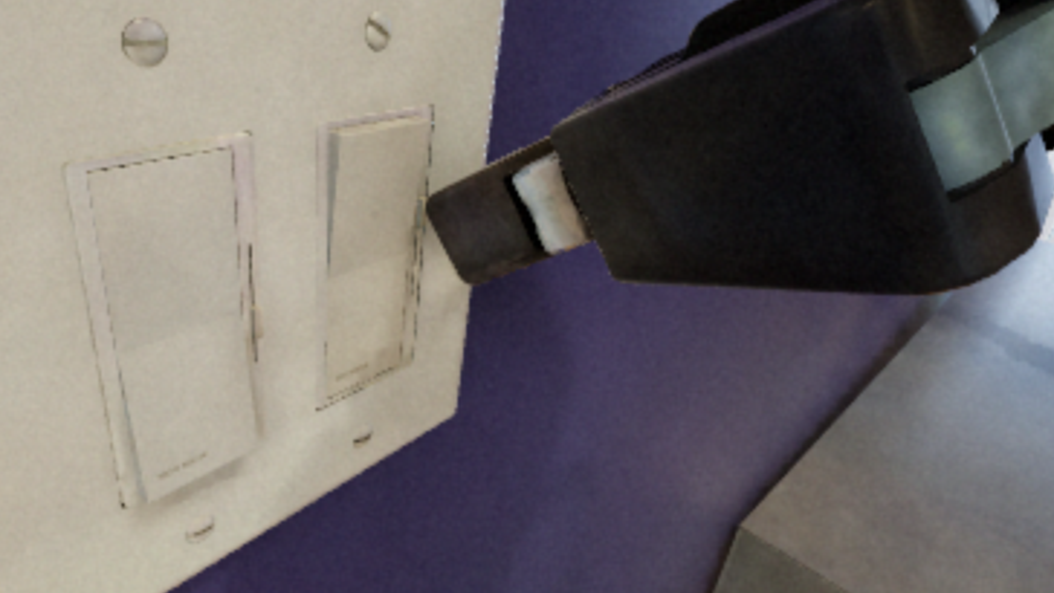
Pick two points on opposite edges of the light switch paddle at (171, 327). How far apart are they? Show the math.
Physical size ≈ 2.3 cm
Edges: (113, 337), (242, 316)
Size in the image = √((242 - 113)² + (337 - 316)²) = 131 px
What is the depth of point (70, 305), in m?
0.108
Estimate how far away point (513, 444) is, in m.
0.258
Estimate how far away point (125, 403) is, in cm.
12.0
